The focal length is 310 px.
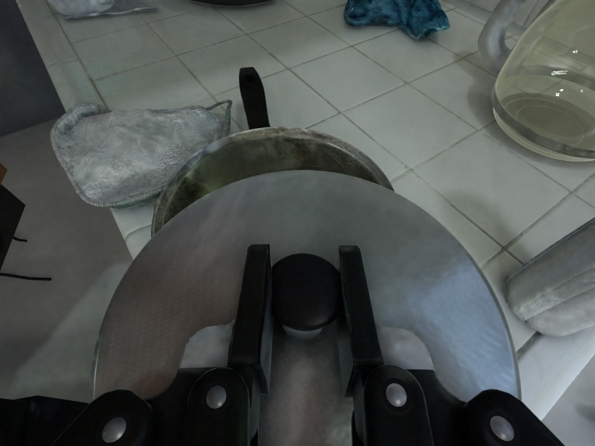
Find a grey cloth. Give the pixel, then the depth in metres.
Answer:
[135,151], 0.298 metres

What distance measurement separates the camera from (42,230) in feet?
4.381

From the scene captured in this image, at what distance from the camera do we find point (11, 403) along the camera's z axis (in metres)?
0.413

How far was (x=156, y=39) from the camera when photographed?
0.454 m

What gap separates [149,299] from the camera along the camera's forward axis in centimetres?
12.1

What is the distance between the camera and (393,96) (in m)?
0.388

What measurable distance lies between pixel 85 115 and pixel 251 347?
0.357 meters

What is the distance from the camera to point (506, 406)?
2.37 inches

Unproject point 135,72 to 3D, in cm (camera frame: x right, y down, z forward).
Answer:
(-21.1, -19.7, 40.7)

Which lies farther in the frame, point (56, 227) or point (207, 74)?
point (56, 227)

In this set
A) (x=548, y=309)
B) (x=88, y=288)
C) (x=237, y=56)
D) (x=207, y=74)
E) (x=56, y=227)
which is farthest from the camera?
(x=56, y=227)

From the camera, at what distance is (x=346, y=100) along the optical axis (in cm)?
38.2

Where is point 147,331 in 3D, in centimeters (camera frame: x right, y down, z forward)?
(-5.5, 4.0, 11.4)

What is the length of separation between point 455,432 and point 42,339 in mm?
1426

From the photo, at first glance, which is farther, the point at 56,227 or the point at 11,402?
the point at 56,227

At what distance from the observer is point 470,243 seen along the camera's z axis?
0.271 m

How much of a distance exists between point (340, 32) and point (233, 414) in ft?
1.761

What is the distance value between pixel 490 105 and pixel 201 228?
0.398m
